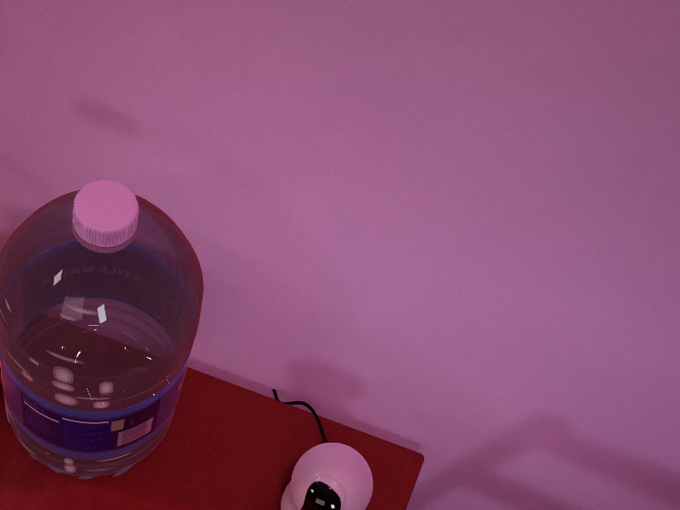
Pixel 79,479 or the large clear water bottle at 119,347, which one's closer? Return JSON.
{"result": "large clear water bottle at 119,347"}

Is the distance from the camera to pixel 96,450 greater than the distance to pixel 393,486? Return JSON.
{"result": false}

How much is the distance from the large clear water bottle at 119,347 to pixel 79,479, in cm? Return JSON.
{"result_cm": 28.1}

What depth would a depth sensor at the camera report for pixel 183,445, in cm? Return JSON.
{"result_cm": 101.2}

Distance from camera: which is greater, pixel 119,221 or pixel 216,443? Return JSON.
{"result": "pixel 216,443"}

Estimate the distance between the camera and pixel 370,509. [cm] Return JSON.
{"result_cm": 102.4}

